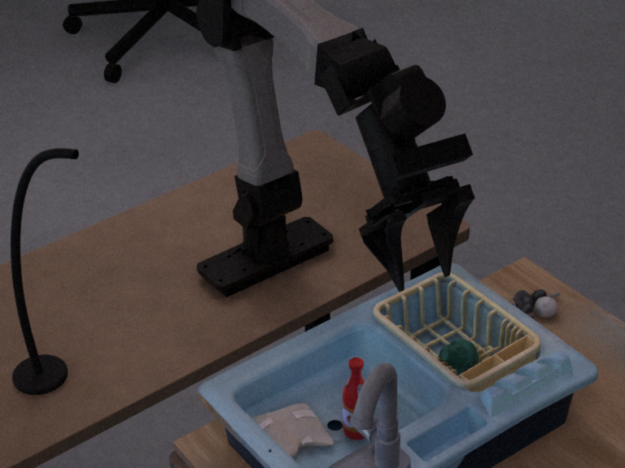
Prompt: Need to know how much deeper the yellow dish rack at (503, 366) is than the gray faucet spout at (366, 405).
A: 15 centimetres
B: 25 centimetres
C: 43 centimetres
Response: B

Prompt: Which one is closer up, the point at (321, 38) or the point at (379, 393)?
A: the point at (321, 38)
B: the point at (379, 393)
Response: B

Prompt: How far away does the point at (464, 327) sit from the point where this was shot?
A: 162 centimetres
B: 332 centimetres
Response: A

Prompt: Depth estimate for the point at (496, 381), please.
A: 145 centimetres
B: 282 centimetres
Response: A

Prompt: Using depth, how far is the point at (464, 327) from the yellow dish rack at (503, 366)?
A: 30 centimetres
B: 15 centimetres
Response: B

